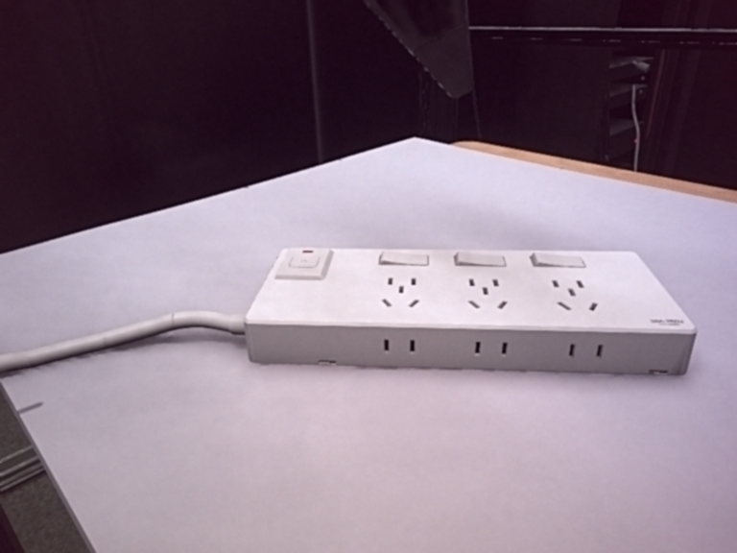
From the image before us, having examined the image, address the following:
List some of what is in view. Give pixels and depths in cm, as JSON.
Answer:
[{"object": "white power cord", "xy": [7, 366], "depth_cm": 27.2}, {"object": "white power strip", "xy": [614, 333], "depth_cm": 25.3}]

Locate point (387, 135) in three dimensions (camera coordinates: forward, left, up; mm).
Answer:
(1818, -63, 471)

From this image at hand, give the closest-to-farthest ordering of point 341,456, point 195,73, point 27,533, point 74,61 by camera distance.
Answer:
point 341,456
point 27,533
point 74,61
point 195,73

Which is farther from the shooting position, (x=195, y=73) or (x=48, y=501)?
(x=195, y=73)

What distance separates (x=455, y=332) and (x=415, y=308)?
2.5 cm

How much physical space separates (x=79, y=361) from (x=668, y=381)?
29.6 centimetres

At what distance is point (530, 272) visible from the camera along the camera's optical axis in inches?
12.00

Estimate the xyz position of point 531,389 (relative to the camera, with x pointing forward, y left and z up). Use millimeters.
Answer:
(256, -77, -53)

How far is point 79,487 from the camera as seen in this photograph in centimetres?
21.1

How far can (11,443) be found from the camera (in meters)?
1.16

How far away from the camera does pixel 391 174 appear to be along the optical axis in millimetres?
559

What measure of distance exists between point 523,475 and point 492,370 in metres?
0.07

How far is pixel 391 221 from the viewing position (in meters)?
0.45

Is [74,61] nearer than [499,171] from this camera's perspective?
No

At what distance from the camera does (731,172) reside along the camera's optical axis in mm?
1758

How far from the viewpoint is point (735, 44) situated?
3.308 feet

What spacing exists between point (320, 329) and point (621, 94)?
186.5 cm

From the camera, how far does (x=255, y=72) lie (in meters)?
1.43
